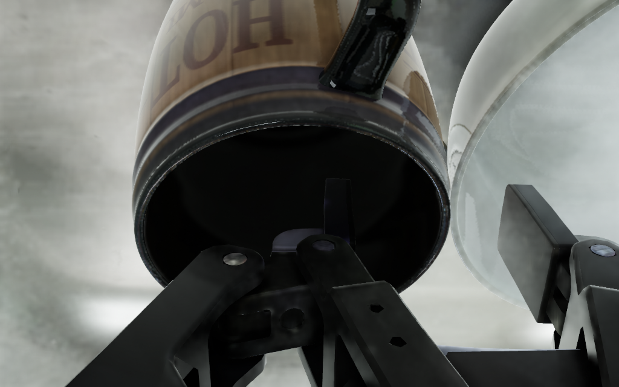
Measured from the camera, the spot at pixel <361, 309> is 10 cm away.
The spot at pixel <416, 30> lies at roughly 24 cm from the camera.
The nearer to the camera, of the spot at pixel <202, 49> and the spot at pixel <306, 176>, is the spot at pixel <202, 49>.
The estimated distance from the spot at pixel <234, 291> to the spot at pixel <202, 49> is 7 cm.
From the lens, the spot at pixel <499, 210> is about 28 cm away.
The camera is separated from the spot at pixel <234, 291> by 11 cm.
